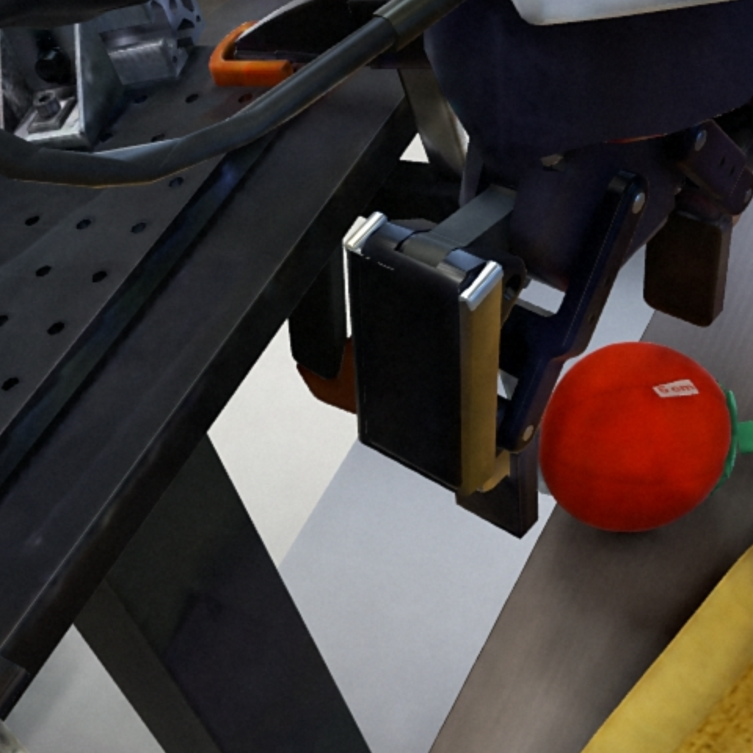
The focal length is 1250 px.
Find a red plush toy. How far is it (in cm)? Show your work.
Pixel: (651, 418)
Endpoints: (637, 342), (703, 500)
Apparent size = √((703 − 637)² + (500 − 342)²) = 171 px
Physical size ≈ 4.6 cm
Distance = focal length × physical size / apparent size = 1250 × 4.6 / 171 = 33.6 cm
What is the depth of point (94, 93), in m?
0.47
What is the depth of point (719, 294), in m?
0.35
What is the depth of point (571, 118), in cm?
24.1
